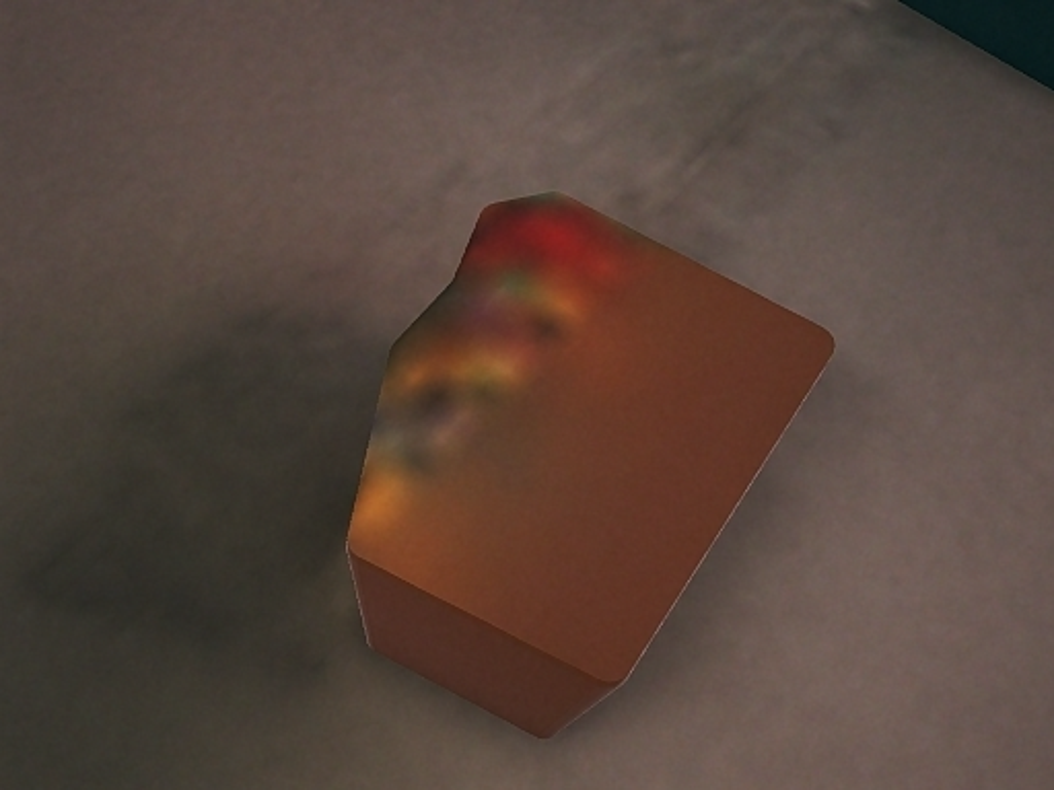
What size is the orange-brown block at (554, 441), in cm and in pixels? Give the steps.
True size ≈ 19.4 cm
Endpoints: (409, 669), (676, 251)
Size in the image = √((676 − 409)² + (669 − 251)²) = 496 px
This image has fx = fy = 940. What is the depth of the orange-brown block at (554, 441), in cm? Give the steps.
Distance = focal length × true size / size in the image = 940 × 19.4 / 496 = 36.8 cm
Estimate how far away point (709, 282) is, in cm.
36.8
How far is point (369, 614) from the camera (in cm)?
35.4
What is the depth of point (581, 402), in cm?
34.6
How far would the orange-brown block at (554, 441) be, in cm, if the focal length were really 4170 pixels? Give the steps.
Distance = focal length × true size / size in the image = 4170 × 19.4 / 496 = 163.1 cm
